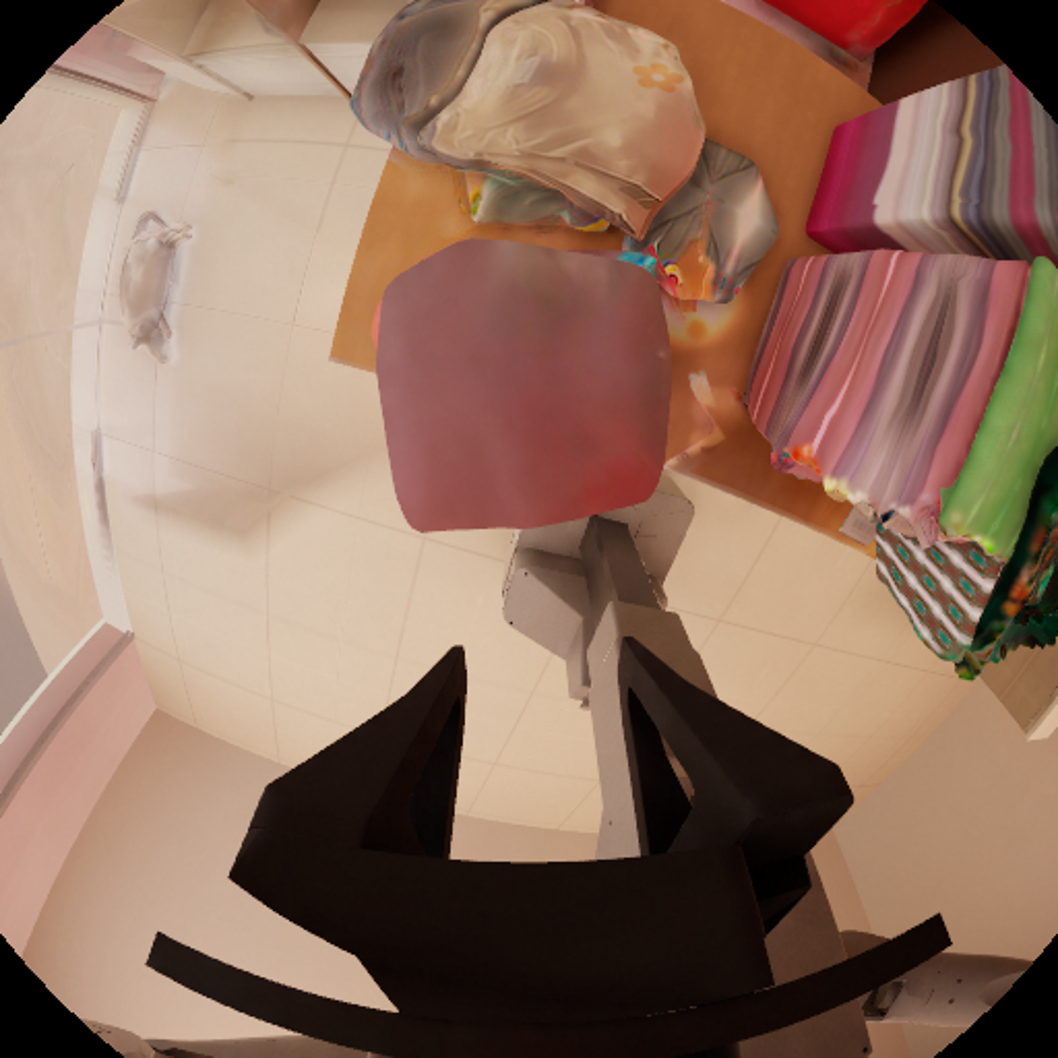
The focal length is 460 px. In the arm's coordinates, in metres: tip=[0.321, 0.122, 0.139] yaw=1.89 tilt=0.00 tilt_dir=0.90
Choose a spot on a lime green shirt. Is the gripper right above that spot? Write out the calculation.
Lime green shirt: at (986, 470)
Where the gripper would land: (534, 460)
Gap right in the image ~ 0.227 m
Gap up in the image ~ 0.049 m, ignoring height (the point only appears below the landing spot because of the viewpoint)
Image right, in the arm's axes = (cos(yaw), sin(yaw)) = (cos(1.89), sin(1.89)) = (-0.314, 0.949)
Image up, in the arm's axes = (-sin(yaw), cos(yaw)) = (-0.949, -0.314)
Move = gap right * image right + gap up * image up = 0.227 * (-0.314, 0.949) + 0.049 * (-0.949, -0.314) = (-0.118, 0.200) m
Goal = tip + move = (0.321, 0.122) + (-0.118, 0.200) = (0.203, 0.322) m
Distance to move = sqrt((-0.118)**2 + 0.200**2) = 0.232 m
Lined up (within 0.02 m)? 0.232 >= 0.02, so no
